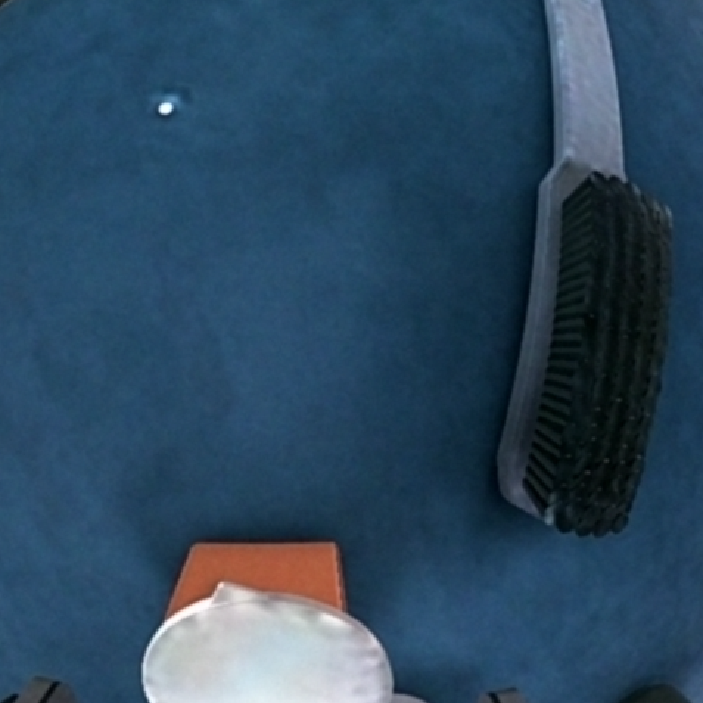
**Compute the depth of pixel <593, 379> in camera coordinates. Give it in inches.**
3.7

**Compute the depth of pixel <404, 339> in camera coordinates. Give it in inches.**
4.5

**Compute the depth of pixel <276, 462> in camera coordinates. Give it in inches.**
4.3

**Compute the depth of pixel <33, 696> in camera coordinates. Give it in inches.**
1.8

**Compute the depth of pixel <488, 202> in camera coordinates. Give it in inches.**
4.6

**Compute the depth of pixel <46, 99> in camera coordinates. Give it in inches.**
3.9

